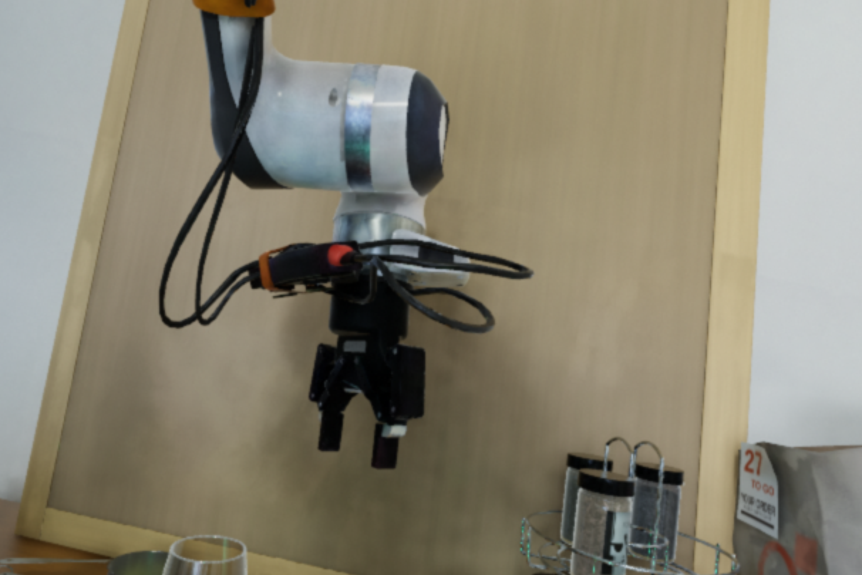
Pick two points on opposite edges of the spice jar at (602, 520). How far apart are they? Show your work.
True size ≈ 4.9 cm
Endpoints: (599, 556), (605, 495)
Size in pixels = √((605 - 599)² + (556 - 495)²) = 61 px
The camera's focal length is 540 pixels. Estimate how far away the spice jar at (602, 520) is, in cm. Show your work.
Distance from the camera = focal length · true size / size in pixels = 540 · 4.9 / 61 = 43.4 cm
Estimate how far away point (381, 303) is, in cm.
46.6
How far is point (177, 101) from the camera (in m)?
0.81
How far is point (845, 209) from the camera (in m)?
0.69
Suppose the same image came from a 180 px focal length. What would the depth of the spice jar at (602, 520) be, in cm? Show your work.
Distance from the camera = focal length · true size / size in pixels = 180 · 4.9 / 61 = 14.5 cm
